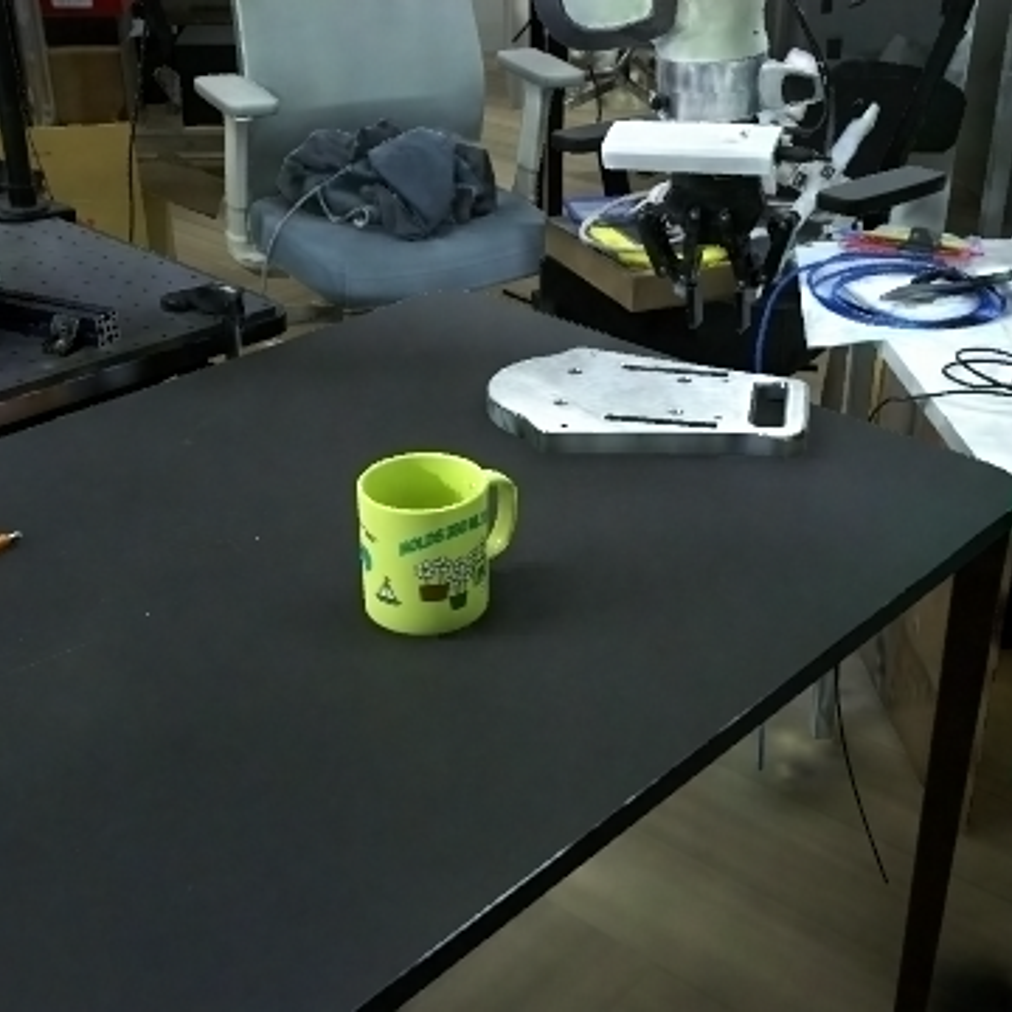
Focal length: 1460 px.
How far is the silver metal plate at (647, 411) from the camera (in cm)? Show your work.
Real size ≈ 28.1 cm
Opposite edges: (486, 398), (809, 406)
Size in the image = √((809 - 486)² + (406 - 398)²) = 323 px
Depth = focal length · real size / size in the image = 1460 · 28.1 / 323 = 127.0 cm
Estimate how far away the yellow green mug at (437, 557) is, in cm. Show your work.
Real size ≈ 12.6 cm
Opposite edges: (437, 453), (437, 634)
Size in the image = 634 - 453 = 181 px
Depth = focal length · real size / size in the image = 1460 · 12.6 / 181 = 101.6 cm
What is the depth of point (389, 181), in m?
2.549
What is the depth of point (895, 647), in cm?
214.2
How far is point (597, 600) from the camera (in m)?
1.026
